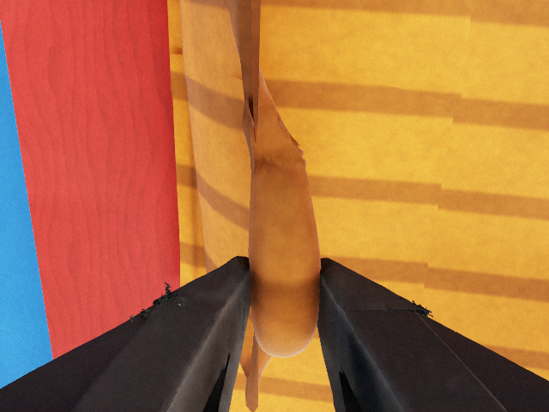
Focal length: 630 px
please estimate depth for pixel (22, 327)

about 32.4 centimetres

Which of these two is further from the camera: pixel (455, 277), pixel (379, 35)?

pixel (455, 277)

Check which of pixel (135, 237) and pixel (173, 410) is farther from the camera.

pixel (135, 237)

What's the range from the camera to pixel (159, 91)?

about 17.9 centimetres

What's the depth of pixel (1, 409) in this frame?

about 6.5 centimetres

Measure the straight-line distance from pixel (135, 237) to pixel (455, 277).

about 10.0 centimetres

